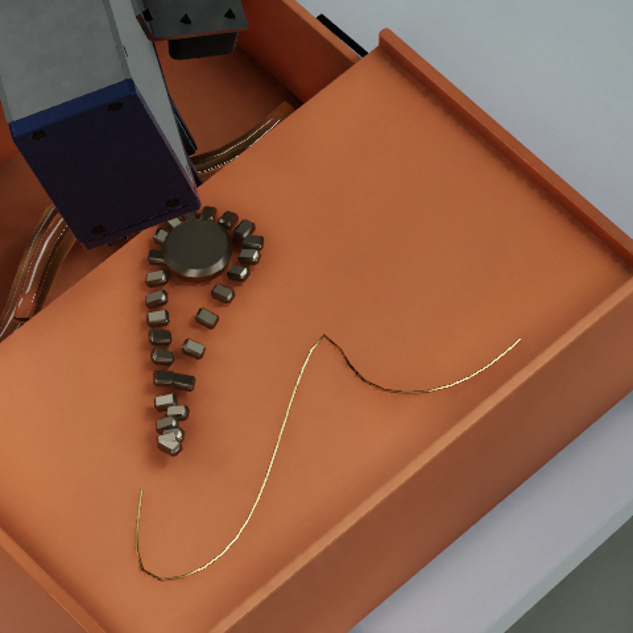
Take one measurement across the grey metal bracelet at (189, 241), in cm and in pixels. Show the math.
Real size ≈ 2.9 cm
Endpoints: (155, 233), (231, 252)
Size in the image = √((231 - 155)² + (252 - 233)²) = 78 px
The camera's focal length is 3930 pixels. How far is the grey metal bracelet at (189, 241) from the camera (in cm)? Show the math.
Depth = focal length · real size / size in the image = 3930 · 2.9 / 78 = 146.1 cm
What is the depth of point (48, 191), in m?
1.31
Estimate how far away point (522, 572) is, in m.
1.43
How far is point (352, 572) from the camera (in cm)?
137.8
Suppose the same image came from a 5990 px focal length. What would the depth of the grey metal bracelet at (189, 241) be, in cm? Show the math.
Depth = focal length · real size / size in the image = 5990 · 2.9 / 78 = 222.7 cm
